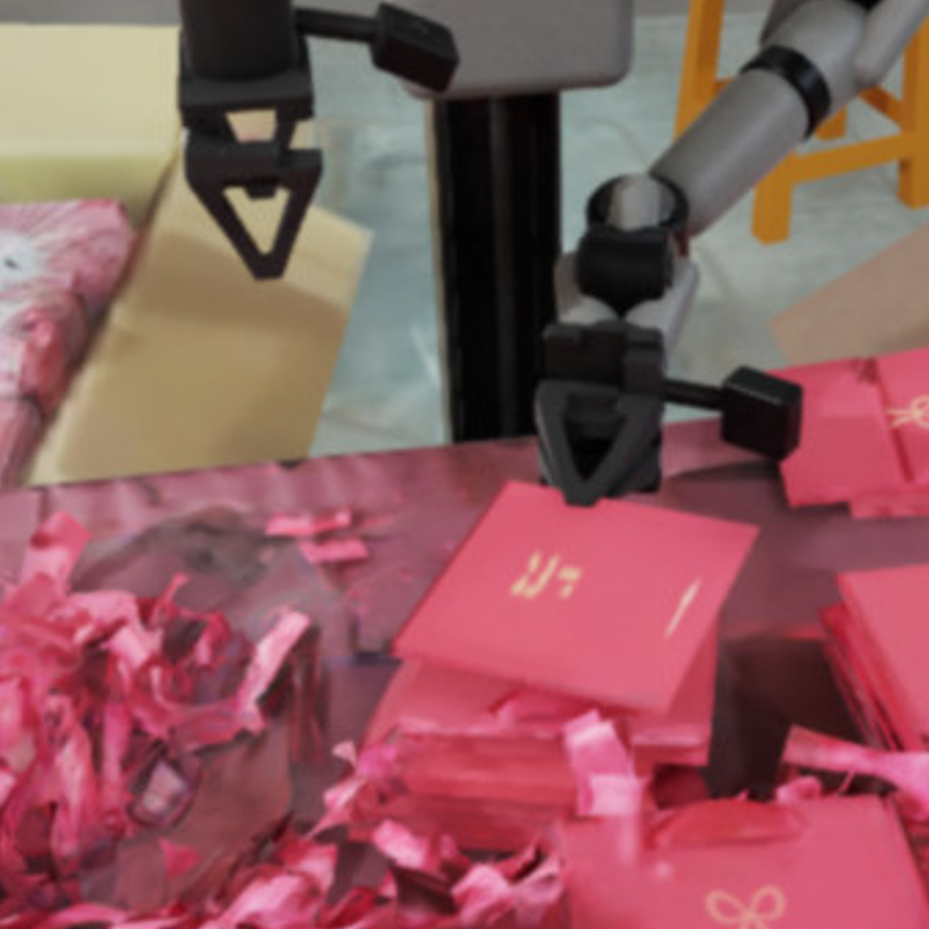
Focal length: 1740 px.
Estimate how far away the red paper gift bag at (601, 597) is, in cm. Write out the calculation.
Physical size ≈ 13.7 cm
Opposite edges: (446, 563), (710, 621)
Apparent size = √((710 - 446)² + (621 - 563)²) = 270 px
Depth = focal length × physical size / apparent size = 1740 × 13.7 / 270 = 88.3 cm
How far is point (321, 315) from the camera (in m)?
1.531
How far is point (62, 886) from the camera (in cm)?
80.1
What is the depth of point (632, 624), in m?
0.820
